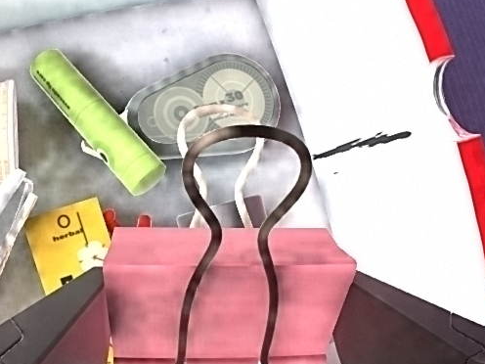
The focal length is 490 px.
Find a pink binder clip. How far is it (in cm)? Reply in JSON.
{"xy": [250, 313], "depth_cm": 9.9}
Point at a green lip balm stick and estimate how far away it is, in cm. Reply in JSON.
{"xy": [107, 128], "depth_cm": 18.7}
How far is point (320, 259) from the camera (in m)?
0.09
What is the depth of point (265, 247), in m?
0.09
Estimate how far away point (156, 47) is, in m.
0.23
